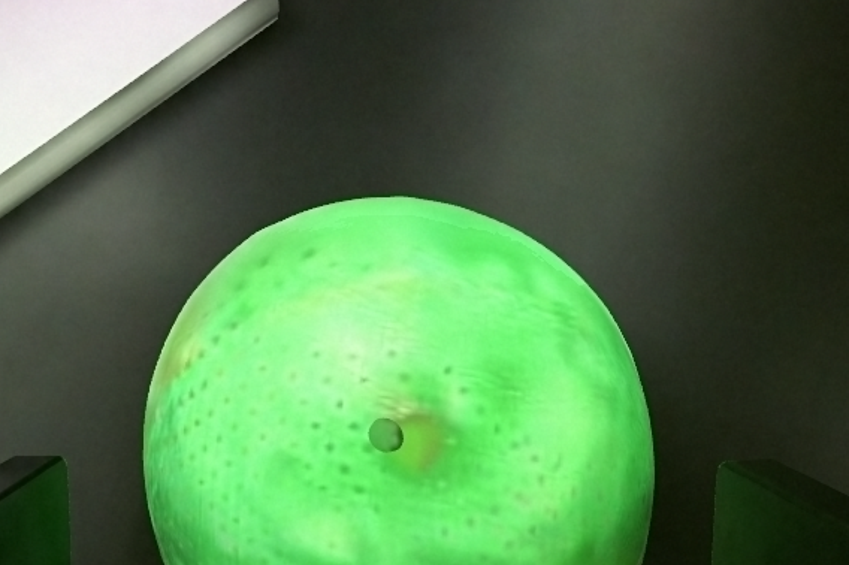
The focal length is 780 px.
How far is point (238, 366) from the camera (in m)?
0.094
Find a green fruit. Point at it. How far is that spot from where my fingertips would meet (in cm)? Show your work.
Where the fingertips would meet: at (389, 501), depth ≈ 11.9 cm
Green fruit: at (396, 354), depth ≈ 8.9 cm
Forward = object depth − fingertip depth = 8.9 − 11.9 = -3.0 cm
Right of the fingertips ≈ 0.0 cm
Down from the fingertips ≈ -2.4 cm
Total distance = √(forward² + right² + down²) = √((-3.0)² + 0.0² + (-2.4)²) = 3.8 cm
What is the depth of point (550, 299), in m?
0.096
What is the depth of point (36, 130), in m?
0.163
